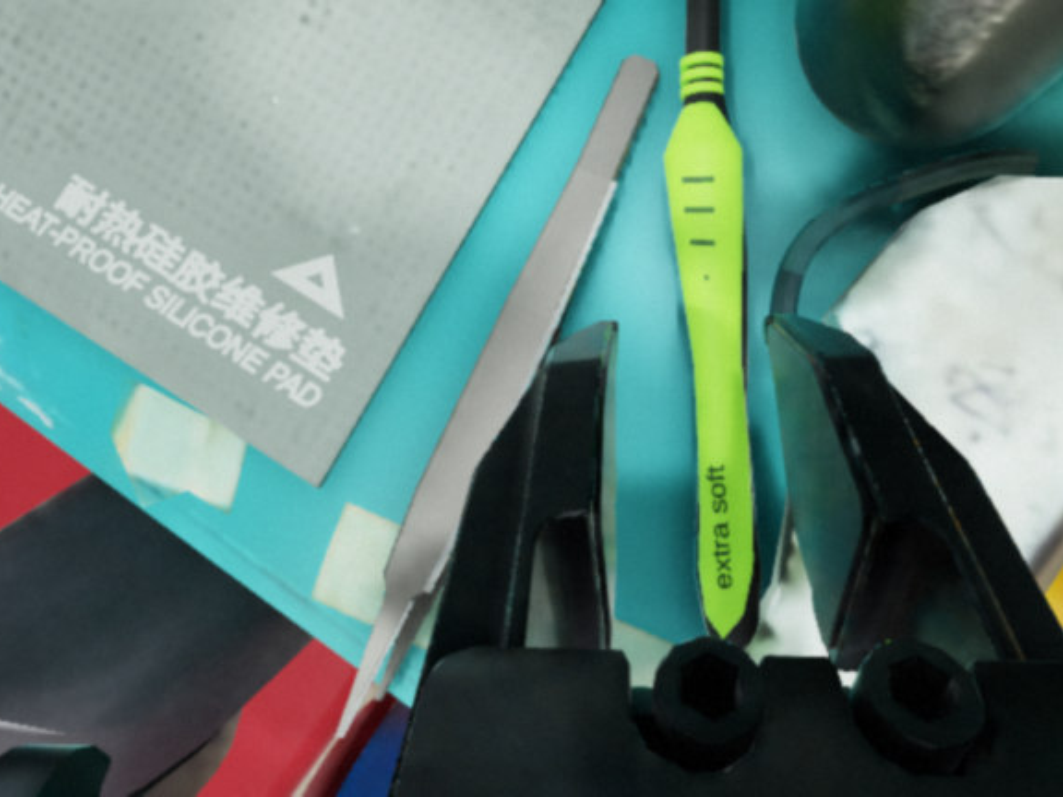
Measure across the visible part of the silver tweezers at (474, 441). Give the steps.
Physical size ≈ 16.2 cm
Endpoints: (336, 735), (653, 61)
Size in pixels = √((653 - 336)² + (735 - 61)²) = 745 px
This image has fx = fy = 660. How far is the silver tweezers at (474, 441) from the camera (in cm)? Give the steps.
Depth = focal length · physical size / size in pixels = 660 · 16.2 / 745 = 14.4 cm
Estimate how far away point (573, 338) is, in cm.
9.6
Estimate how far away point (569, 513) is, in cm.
6.2
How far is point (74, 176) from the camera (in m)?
0.165
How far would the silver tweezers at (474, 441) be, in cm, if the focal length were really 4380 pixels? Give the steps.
Depth = focal length · physical size / size in pixels = 4380 · 16.2 / 745 = 95.2 cm
